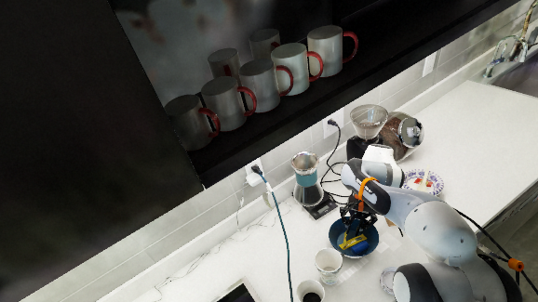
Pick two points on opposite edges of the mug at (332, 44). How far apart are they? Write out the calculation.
Physical size ≈ 11.0 cm
Edge pixels: (326, 26), (341, 70)
Apparent size = √((341 − 326)² + (70 − 26)²) = 46 px
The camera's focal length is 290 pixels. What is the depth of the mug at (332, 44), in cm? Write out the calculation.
Distance = focal length × physical size / apparent size = 290 × 11.0 / 46 = 69.3 cm
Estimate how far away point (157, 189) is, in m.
0.543
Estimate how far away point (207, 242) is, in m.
1.202
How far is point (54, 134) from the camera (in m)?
0.402
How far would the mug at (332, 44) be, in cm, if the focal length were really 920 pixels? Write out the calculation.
Distance = focal length × physical size / apparent size = 920 × 11.0 / 46 = 220.0 cm
